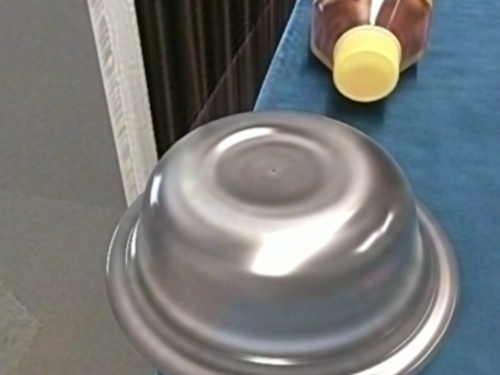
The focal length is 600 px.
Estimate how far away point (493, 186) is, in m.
0.26
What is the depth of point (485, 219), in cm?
24.1
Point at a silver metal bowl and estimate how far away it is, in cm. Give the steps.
Position in the image: (311, 218)
Edge pixels: (148, 178), (428, 362)
Size in the image = √((428 − 148)² + (362 − 178)²) = 335 px
Physical size ≈ 11.1 cm
Distance = focal length × physical size ÷ size in the image = 600 × 11.1 ÷ 335 = 19.9 cm
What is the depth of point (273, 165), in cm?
21.7
